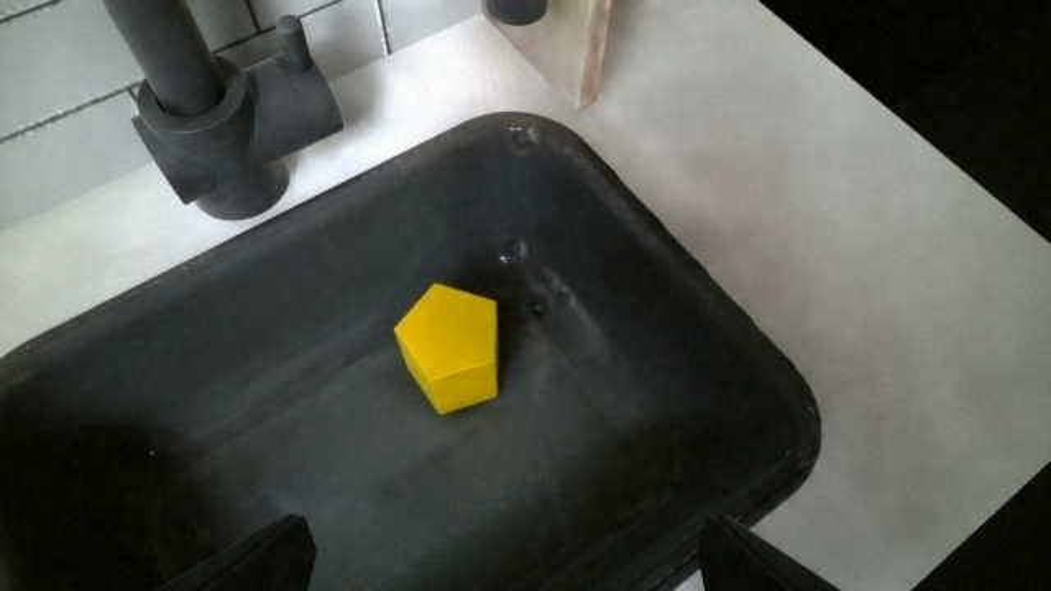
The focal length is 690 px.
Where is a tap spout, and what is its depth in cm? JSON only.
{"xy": [160, 46], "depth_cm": 19.2}
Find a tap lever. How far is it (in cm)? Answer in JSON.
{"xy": [296, 71], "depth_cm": 23.4}
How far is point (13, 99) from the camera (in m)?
0.219
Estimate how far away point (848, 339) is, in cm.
23.7
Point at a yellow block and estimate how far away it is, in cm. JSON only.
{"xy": [436, 342], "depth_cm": 25.4}
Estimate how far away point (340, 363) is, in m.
0.293
